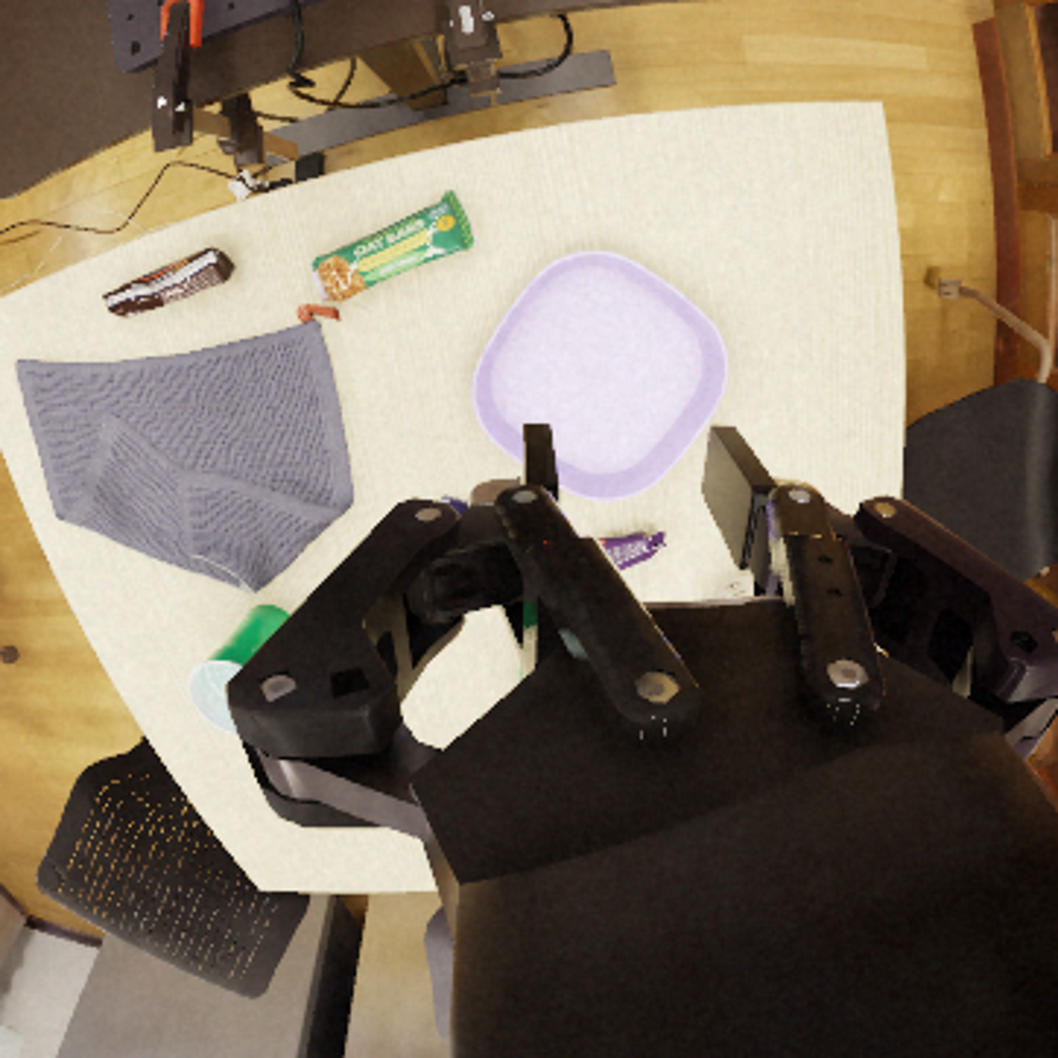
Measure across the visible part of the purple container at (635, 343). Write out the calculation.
True size ≈ 18.4 cm
Edge pixels: (505, 314), (695, 440)
Apparent size = sqrt((695 - 505)^2 + (440 - 314)^2) = 228 px
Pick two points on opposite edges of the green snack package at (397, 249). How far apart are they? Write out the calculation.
True size ≈ 12.8 cm
Edge pixels: (318, 289), (467, 215)
Apparent size = sqrt((467 - 318)^2 + (289 - 215)^2) = 166 px
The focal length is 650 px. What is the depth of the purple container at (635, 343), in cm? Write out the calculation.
Distance = focal length * true size / apparent size = 650 * 18.4 / 228 = 52.5 cm
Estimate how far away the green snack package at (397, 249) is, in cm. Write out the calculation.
Distance = focal length * true size / apparent size = 650 * 12.8 / 166 = 50.1 cm
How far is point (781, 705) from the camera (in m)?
0.076
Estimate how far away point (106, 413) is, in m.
0.522
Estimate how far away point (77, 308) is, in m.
0.488
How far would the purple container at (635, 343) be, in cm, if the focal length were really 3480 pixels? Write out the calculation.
Distance = focal length * true size / apparent size = 3480 * 18.4 / 228 = 280.8 cm
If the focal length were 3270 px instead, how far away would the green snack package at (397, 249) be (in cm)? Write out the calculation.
Distance = focal length * true size / apparent size = 3270 * 12.8 / 166 = 252.1 cm
